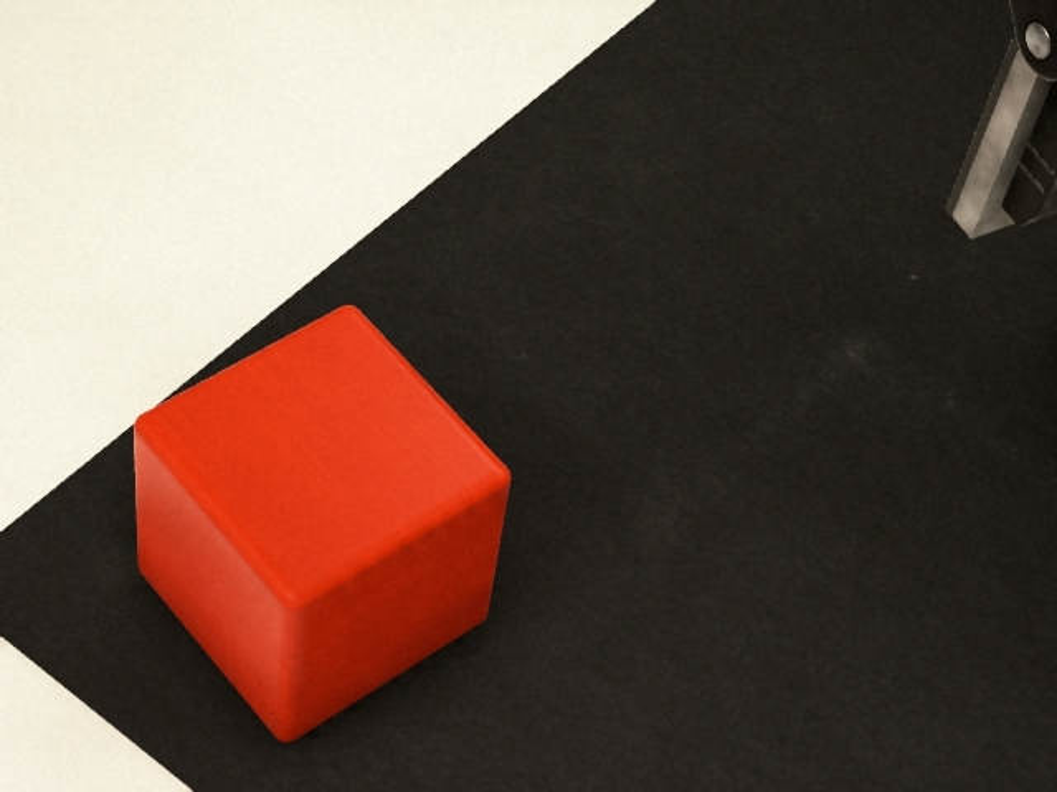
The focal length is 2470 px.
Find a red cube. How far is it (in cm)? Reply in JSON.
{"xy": [388, 520], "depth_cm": 42.8}
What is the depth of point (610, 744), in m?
0.462
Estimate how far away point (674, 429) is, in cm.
51.0
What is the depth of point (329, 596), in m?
0.421
